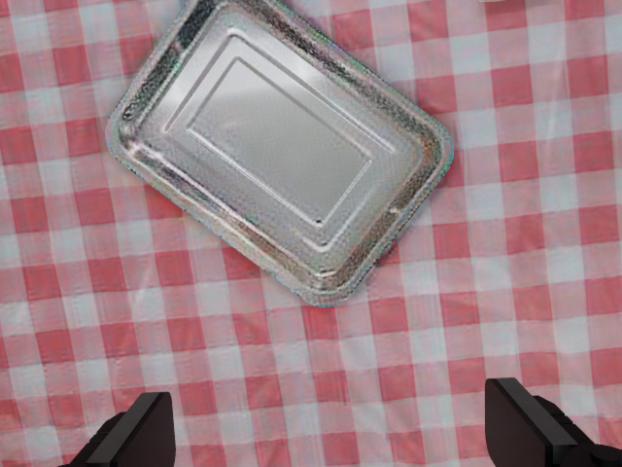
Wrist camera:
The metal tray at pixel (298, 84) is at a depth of 44 centimetres.
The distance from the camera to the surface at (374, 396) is 46 centimetres.
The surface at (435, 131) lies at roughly 42 centimetres from the camera.
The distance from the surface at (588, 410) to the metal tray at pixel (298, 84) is 38 centimetres.
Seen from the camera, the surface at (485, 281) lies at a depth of 45 centimetres.
